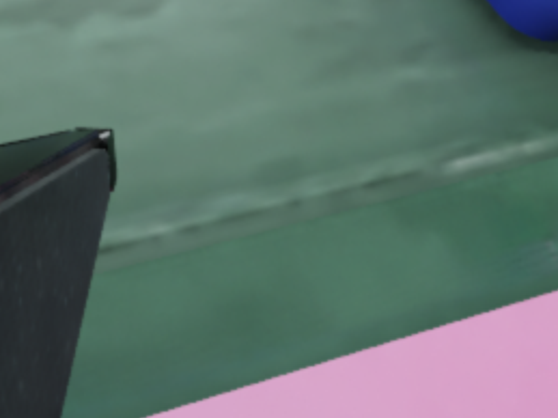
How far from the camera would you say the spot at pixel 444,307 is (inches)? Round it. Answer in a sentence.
Looking through the camera, the spot at pixel 444,307 is about 13 in away.
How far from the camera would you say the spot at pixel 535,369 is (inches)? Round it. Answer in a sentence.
Looking through the camera, the spot at pixel 535,369 is about 13 in away.
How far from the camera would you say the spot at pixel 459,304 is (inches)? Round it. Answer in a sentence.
Looking through the camera, the spot at pixel 459,304 is about 13 in away.
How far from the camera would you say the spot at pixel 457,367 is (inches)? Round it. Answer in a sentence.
Looking through the camera, the spot at pixel 457,367 is about 13 in away.
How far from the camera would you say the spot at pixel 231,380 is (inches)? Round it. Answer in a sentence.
Looking through the camera, the spot at pixel 231,380 is about 12 in away.
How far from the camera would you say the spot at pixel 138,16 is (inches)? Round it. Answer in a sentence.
Looking through the camera, the spot at pixel 138,16 is about 14 in away.
